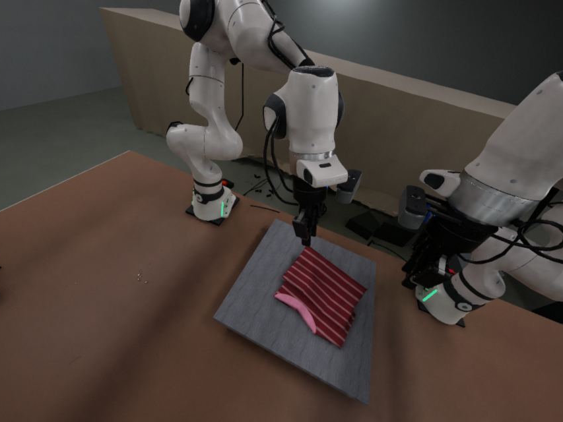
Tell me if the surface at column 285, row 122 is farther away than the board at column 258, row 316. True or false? false
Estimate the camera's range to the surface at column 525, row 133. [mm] approx. 240 millimeters
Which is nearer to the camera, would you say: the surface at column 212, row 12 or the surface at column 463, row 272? the surface at column 212, row 12
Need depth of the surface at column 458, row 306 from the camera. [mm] approx. 737 millimeters
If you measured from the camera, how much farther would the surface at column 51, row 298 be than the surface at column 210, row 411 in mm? approx. 90 millimeters
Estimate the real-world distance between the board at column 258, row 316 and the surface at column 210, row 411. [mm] approx. 237 millimeters
